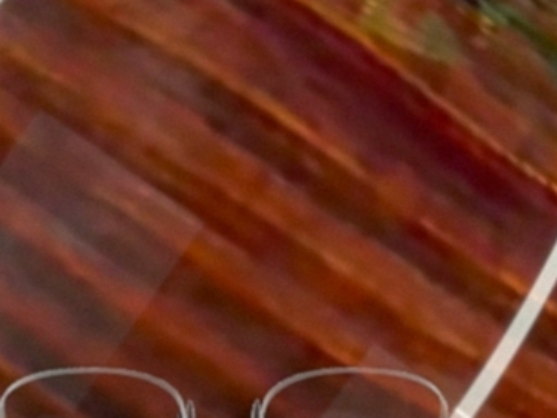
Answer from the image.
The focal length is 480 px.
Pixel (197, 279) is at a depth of 12.3 cm.
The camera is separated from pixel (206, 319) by 12.2 cm.
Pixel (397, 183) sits 13.4 cm from the camera.
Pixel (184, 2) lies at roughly 13.4 cm from the camera.
